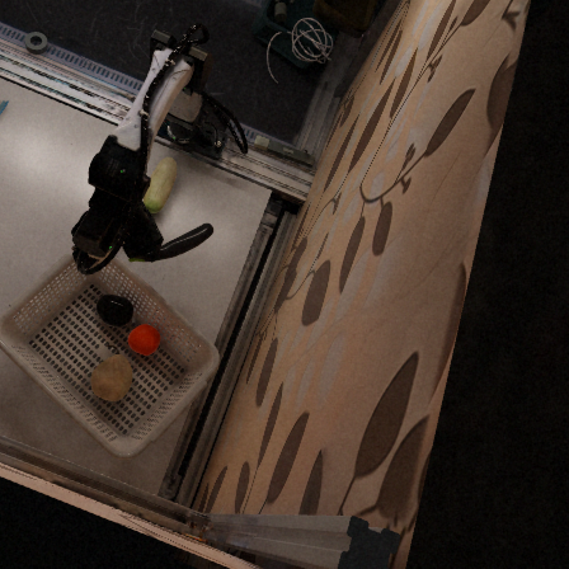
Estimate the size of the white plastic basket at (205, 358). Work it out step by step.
Actual span ~ 35.6 cm
Edges: (34, 281), (179, 416)
Span in pixels = sqrt((179 - 34)**2 + (416 - 281)**2) = 198 px
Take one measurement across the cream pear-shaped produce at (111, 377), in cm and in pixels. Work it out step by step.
Actual span ~ 8.8 cm
Edges: (101, 398), (123, 355)
Span in pixels = sqrt((123 - 101)**2 + (398 - 355)**2) = 48 px
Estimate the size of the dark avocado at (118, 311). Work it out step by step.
Actual span ~ 7.5 cm
Edges: (95, 306), (133, 315)
Span in pixels = sqrt((133 - 95)**2 + (315 - 306)**2) = 39 px
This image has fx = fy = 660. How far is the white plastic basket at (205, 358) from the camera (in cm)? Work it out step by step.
Depth = focal length * actual span / span in pixels = 660 * 35.6 / 198 = 118.7 cm
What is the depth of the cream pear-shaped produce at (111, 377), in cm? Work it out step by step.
Depth = focal length * actual span / span in pixels = 660 * 8.8 / 48 = 121.0 cm
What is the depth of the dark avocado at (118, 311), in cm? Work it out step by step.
Depth = focal length * actual span / span in pixels = 660 * 7.5 / 39 = 126.9 cm
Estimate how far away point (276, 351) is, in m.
1.036
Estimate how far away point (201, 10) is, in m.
1.617
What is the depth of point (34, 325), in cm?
126.0
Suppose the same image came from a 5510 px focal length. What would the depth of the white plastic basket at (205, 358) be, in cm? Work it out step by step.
Depth = focal length * actual span / span in pixels = 5510 * 35.6 / 198 = 990.7 cm
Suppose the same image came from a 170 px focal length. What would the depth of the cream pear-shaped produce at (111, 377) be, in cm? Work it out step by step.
Depth = focal length * actual span / span in pixels = 170 * 8.8 / 48 = 31.2 cm
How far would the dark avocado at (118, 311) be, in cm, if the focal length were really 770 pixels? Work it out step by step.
Depth = focal length * actual span / span in pixels = 770 * 7.5 / 39 = 148.1 cm
